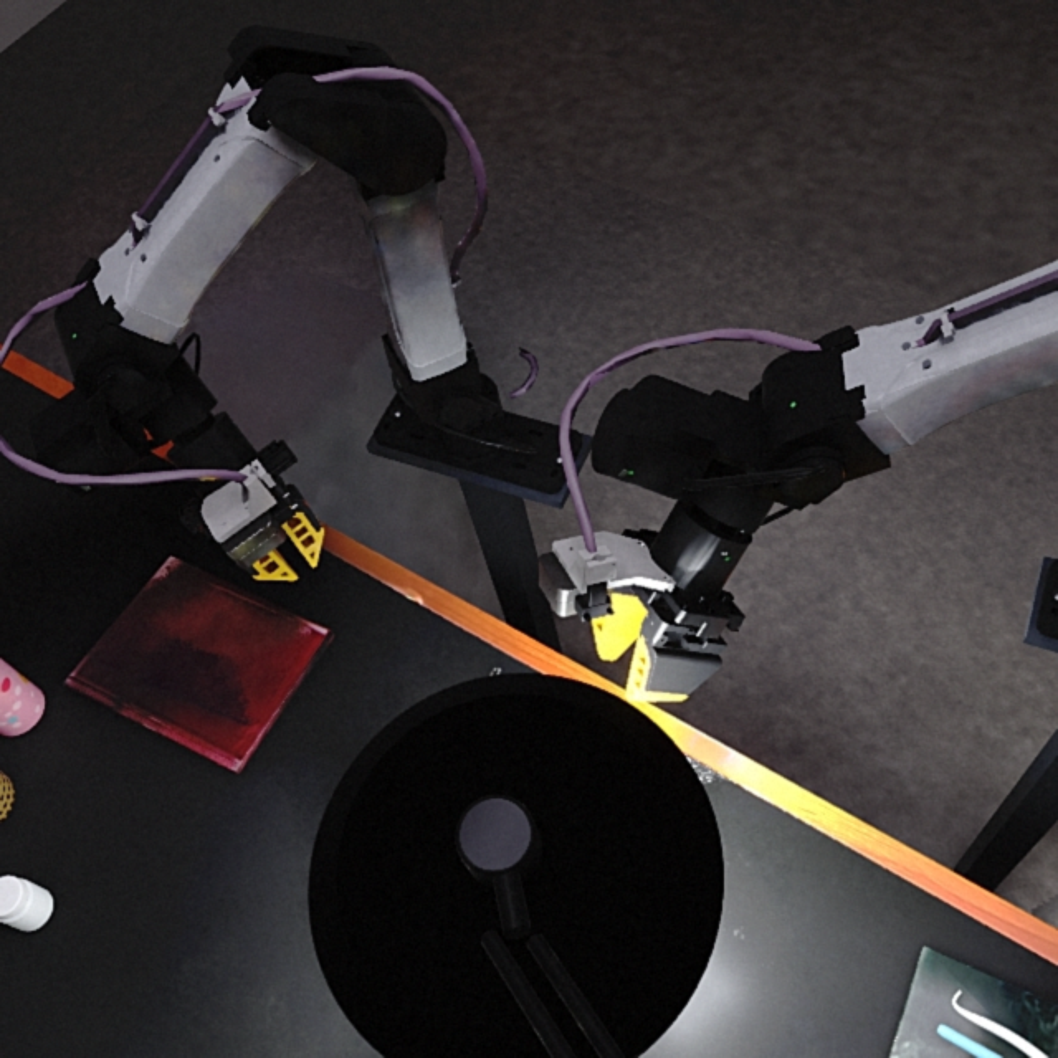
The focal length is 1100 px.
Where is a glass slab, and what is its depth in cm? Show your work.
Position in the image: (933, 1009)
Opposite edges: (905, 1002), (1050, 1002)
Size in pixels = 1050 - 905 = 145 px
Actual size ≈ 9.6 cm
Depth = focal length × actual size / size in pixels = 1100 × 9.6 / 145 = 72.8 cm
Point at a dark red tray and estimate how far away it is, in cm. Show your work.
Position in the image: (174, 663)
Opposite edges: (160, 735), (235, 585)
Size in pixels = √((235 - 160)² + (735 - 585)²) = 168 px
Actual size ≈ 15.0 cm
Depth = focal length × actual size / size in pixels = 1100 × 15.0 / 168 = 98.2 cm
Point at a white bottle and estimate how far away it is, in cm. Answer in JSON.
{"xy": [28, 921], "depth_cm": 86.3}
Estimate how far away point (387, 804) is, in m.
0.621
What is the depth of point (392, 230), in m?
0.797
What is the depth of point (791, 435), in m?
0.642
